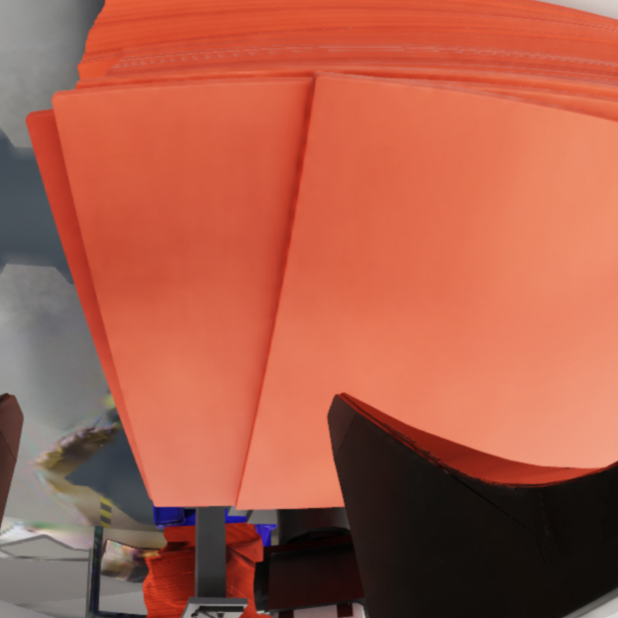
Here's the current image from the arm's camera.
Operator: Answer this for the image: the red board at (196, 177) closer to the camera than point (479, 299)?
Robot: yep
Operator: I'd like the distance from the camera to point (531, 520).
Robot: 6.5 centimeters
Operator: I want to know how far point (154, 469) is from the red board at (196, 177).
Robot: 15.9 centimeters
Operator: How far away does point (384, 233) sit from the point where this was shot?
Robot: 15.3 centimeters
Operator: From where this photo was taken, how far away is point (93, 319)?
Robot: 17.8 centimeters
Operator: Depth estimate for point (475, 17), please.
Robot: 25.2 centimeters
